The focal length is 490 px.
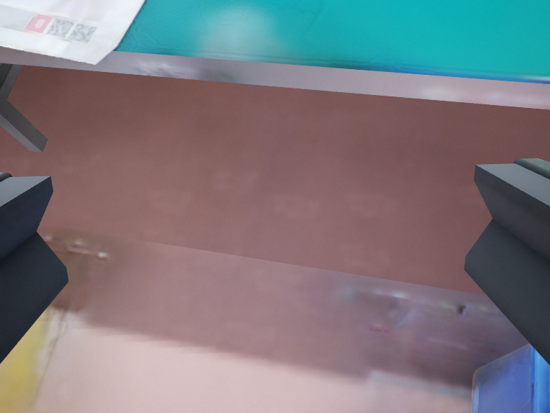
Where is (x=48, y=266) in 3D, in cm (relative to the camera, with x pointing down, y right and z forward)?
(1.1, -4.2, 9.1)

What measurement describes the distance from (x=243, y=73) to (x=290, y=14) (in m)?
0.049

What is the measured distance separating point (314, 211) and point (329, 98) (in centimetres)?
30.8

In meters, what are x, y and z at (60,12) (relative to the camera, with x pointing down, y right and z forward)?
(-0.138, -0.153, 0.346)

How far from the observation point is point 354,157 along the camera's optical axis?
44.94 inches

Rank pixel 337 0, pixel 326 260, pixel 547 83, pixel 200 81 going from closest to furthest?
pixel 547 83 → pixel 337 0 → pixel 326 260 → pixel 200 81

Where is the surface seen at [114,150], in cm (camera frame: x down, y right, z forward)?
(-14.3, -40.7, 123.9)

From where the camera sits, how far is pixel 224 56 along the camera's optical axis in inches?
12.31

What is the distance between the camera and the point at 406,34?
30.1 centimetres

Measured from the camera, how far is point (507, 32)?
0.292 meters

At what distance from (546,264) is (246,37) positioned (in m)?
0.275

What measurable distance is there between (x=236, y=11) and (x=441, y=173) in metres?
0.868

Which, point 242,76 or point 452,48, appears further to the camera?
point 242,76

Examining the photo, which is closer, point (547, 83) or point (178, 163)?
point (547, 83)

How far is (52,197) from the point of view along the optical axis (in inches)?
47.43

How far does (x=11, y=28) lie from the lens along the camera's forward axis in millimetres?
346

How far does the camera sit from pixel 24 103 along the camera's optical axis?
1341mm

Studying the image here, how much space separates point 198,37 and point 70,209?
0.977 metres

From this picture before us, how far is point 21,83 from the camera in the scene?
1.373m

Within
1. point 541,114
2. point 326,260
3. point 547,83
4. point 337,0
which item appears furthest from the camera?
point 541,114

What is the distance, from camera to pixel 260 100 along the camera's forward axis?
1.243 meters

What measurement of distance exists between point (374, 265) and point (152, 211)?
52.7 cm

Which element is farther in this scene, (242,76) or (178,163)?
(178,163)
